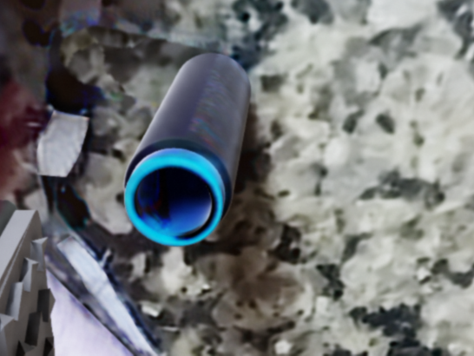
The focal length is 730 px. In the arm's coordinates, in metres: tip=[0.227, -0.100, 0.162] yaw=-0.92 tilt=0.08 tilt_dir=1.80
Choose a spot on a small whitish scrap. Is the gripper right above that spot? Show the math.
Small whitish scrap: pixel (57, 135)
Spot straight below the gripper: (294, 67)
Offset right in the picture ≈ -0.054 m
Offset up in the picture ≈ -0.016 m
Picture right, in the arm's axes = (cos(yaw), sin(yaw)) = (cos(-0.92), sin(-0.92)) = (0.606, -0.796)
Picture up, in the arm's axes = (-sin(yaw), cos(yaw)) = (0.796, 0.606)
Move = offset right × picture right + offset up × picture up = -0.054 × (0.606, -0.796) + (-0.016) × (0.796, 0.606) = (-0.045, 0.033) m
Target = tip + move = (0.227, -0.100) + (-0.045, 0.033) = (0.182, -0.067) m
Distance to move = √((-0.045)² + 0.033²) = 0.056 m
Lined up (within 0.02 m)? 0.056 ≥ 0.02, so no
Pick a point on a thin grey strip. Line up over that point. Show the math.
Thin grey strip: pixel (100, 290)
Spot straight below the gripper: (294, 67)
Offset right in the picture ≈ -0.045 m
Offset up in the picture ≈ -0.056 m
Picture right, in the arm's axes = (cos(yaw), sin(yaw)) = (cos(-0.92), sin(-0.92)) = (0.606, -0.796)
Picture up, in the arm's axes = (-sin(yaw), cos(yaw)) = (0.796, 0.606)
Move = offset right × picture right + offset up × picture up = -0.045 × (0.606, -0.796) + (-0.056) × (0.796, 0.606) = (-0.072, 0.002) m
Target = tip + move = (0.227, -0.100) + (-0.072, 0.002) = (0.155, -0.098) m
Distance to move = √((-0.072)² + 0.002²) = 0.072 m
Lined up to begin with (within 0.02 m)? 0.072 ≥ 0.02, so no
